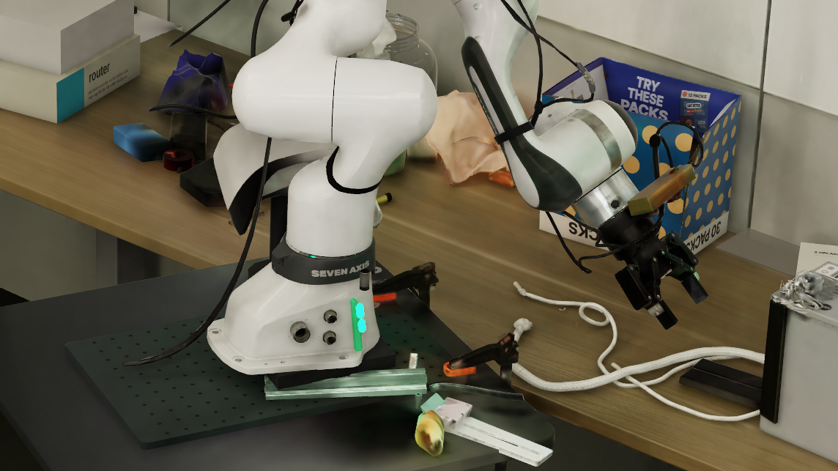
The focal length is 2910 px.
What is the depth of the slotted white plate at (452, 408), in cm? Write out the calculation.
Actual size ~ 16.2 cm
Edge pixels: (435, 409), (552, 454)
Size in the image = sqrt((552 - 435)**2 + (454 - 409)**2) = 125 px
Distance = focal length * actual size / size in the image = 2910 * 16.2 / 125 = 377.1 cm
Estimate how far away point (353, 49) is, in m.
3.73
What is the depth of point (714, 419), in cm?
393.2
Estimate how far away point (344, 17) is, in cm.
368.3
